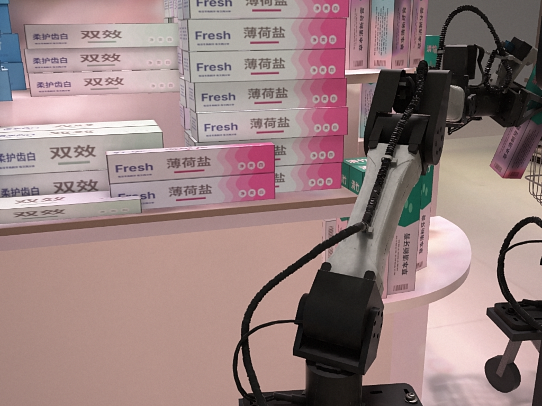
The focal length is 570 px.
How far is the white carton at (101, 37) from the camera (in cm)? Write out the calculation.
Physical span ≈ 3.6 cm
Edges: (101, 23), (101, 47)
Span in pixels = 47 - 23 = 24 px
Depth = focal length * physical span / span in pixels = 570 * 3.6 / 24 = 85.5 cm
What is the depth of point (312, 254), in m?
0.61
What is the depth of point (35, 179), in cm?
79.0
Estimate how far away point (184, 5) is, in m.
0.79
